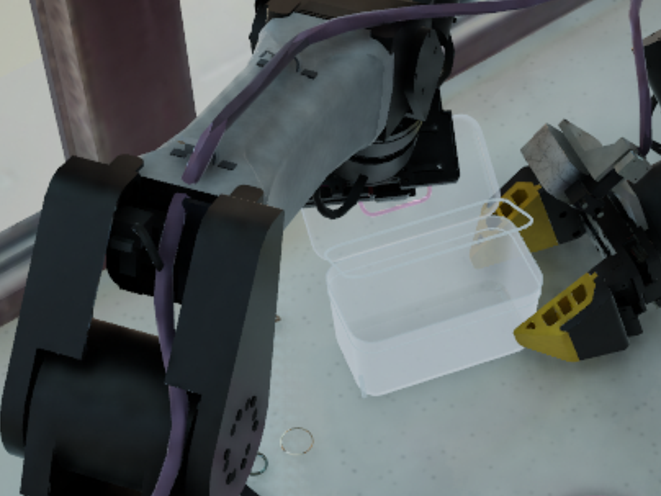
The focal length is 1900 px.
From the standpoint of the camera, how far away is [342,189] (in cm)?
107.8

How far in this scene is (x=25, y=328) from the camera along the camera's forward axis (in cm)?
74.5

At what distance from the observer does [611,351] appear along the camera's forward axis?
1175 millimetres

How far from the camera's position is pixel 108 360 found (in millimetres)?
746

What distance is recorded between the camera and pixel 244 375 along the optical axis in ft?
2.428

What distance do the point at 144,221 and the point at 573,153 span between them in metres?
0.453

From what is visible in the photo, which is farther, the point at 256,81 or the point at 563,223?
the point at 563,223

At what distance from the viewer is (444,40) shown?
1.013 meters

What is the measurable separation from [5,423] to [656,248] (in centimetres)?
53.7

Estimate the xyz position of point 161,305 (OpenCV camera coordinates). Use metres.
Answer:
(-0.065, 0.022, 0.734)

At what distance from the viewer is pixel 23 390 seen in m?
0.747

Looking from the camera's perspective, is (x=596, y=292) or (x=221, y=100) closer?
(x=221, y=100)

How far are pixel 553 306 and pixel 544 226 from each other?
8.0 centimetres

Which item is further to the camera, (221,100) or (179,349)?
(221,100)

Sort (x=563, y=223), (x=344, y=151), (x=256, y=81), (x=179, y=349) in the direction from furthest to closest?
(x=563, y=223), (x=344, y=151), (x=256, y=81), (x=179, y=349)

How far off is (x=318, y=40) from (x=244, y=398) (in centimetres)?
19.1

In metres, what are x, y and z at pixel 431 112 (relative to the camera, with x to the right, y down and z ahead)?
(0.058, -0.078, 1.093)

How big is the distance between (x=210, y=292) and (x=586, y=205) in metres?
0.435

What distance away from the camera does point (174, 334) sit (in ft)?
2.409

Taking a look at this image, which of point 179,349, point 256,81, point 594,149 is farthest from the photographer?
point 594,149

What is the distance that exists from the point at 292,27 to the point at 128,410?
0.754 feet

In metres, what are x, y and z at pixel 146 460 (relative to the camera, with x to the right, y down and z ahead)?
(-0.071, 0.082, 0.737)

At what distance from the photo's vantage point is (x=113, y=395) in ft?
2.425
